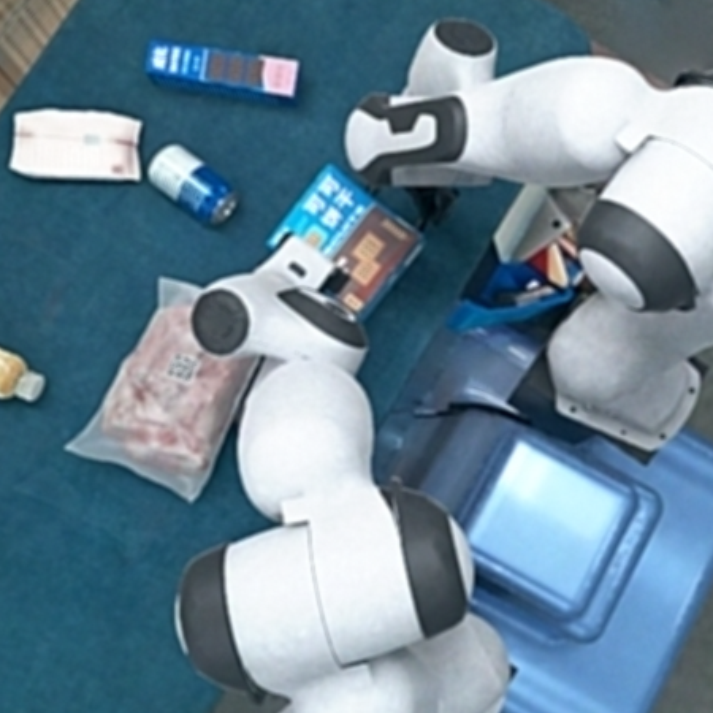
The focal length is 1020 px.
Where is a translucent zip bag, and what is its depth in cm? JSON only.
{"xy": [156, 417], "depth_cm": 131.9}
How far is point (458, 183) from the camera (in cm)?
113.1
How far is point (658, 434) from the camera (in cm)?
144.0
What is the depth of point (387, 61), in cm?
152.2
